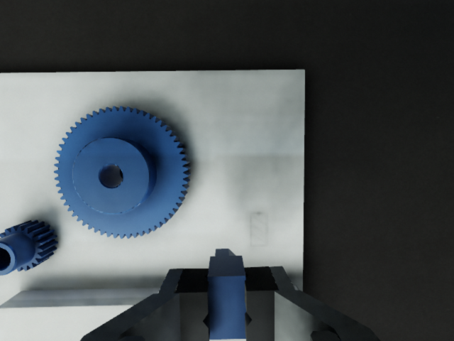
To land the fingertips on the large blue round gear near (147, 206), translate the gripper 4 centimetres to the left, 2 centimetres up and 3 centimetres forward.
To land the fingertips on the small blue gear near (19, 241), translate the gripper 9 centimetres to the left, 1 centimetre up and 2 centimetres forward.
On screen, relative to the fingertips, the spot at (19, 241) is higher.
